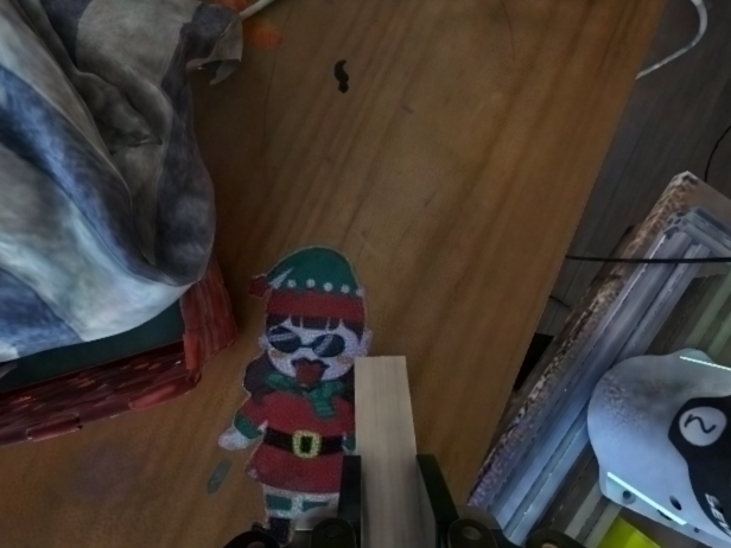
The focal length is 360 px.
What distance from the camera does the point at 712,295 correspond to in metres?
0.412

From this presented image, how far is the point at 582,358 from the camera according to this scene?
42.8 centimetres

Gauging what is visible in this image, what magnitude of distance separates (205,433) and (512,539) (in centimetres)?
36.4

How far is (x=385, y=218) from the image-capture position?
210 mm

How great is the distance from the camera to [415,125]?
214 millimetres

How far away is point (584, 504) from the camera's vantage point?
0.390 m

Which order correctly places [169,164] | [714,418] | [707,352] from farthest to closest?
[707,352], [714,418], [169,164]

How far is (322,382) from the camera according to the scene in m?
0.202

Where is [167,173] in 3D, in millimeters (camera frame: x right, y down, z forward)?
(-66, -33, 117)

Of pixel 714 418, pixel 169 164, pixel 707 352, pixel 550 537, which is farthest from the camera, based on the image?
pixel 707 352

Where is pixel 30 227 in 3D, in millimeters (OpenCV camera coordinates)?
(-91, -13, 95)

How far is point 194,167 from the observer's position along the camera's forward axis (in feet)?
0.423

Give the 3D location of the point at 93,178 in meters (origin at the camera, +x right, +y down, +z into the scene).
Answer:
(-0.072, -0.025, 0.092)

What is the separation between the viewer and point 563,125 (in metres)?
0.217

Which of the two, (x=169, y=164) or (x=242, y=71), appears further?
(x=242, y=71)

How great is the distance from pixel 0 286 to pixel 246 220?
118 millimetres

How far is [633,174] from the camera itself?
1.191 meters

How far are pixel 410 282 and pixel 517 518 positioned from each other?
352 millimetres

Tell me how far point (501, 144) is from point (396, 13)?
10.3cm

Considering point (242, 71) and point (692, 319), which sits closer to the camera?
point (242, 71)

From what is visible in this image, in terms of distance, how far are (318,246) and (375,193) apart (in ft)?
0.150

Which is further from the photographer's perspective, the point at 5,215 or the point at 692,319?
the point at 692,319

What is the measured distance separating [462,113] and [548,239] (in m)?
0.091
